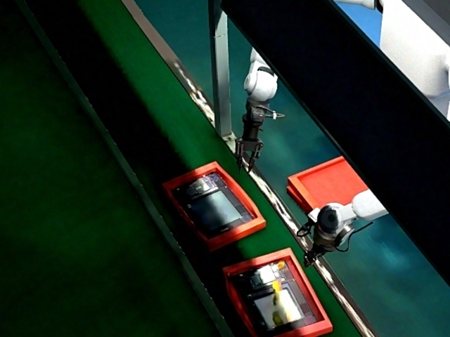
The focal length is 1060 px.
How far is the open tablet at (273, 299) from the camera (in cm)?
335.7
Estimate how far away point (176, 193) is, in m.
3.529
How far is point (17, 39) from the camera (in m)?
4.173
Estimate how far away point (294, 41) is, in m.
2.919
